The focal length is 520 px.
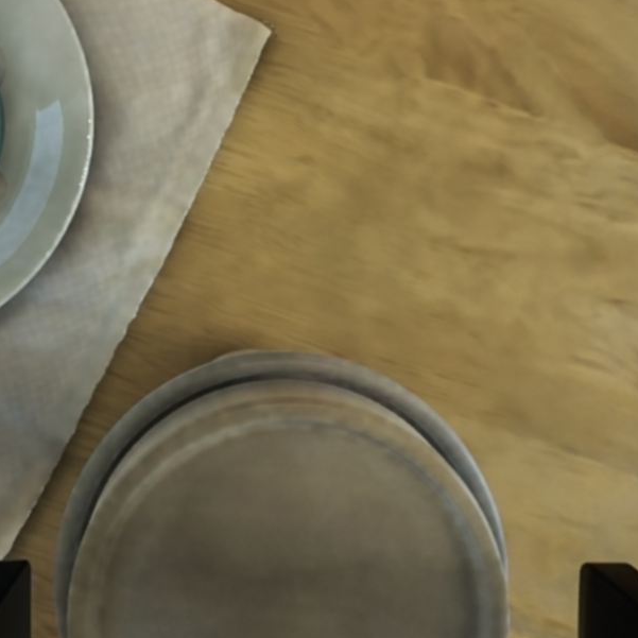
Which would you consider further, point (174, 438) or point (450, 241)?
point (450, 241)

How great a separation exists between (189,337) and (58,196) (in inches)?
2.93

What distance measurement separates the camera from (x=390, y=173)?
0.215 metres

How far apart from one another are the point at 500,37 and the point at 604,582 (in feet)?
0.673

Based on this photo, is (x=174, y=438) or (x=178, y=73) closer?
(x=174, y=438)

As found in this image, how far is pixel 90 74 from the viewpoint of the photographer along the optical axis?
0.186 meters

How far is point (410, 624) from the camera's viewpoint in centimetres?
10.1

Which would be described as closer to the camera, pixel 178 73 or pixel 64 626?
pixel 64 626

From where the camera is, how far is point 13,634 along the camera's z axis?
7.3cm

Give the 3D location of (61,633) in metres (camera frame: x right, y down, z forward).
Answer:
(-0.050, 0.060, 0.100)

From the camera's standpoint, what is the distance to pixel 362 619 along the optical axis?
10.0cm

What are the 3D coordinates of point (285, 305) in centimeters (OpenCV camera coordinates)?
(-1.5, -0.6, 21.2)

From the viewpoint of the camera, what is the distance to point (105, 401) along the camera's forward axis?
7.97 inches

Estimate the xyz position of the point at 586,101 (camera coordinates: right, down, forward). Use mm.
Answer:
(109, -91, 227)

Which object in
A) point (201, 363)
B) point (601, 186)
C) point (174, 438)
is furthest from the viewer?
point (601, 186)

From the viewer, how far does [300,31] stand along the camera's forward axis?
203 mm

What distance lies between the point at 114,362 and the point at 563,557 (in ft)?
0.660

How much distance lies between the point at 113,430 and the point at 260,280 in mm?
118

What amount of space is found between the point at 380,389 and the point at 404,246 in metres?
0.123

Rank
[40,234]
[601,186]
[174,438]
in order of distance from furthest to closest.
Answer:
[601,186]
[40,234]
[174,438]

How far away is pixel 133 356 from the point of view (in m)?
0.203

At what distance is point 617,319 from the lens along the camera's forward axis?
0.781 ft
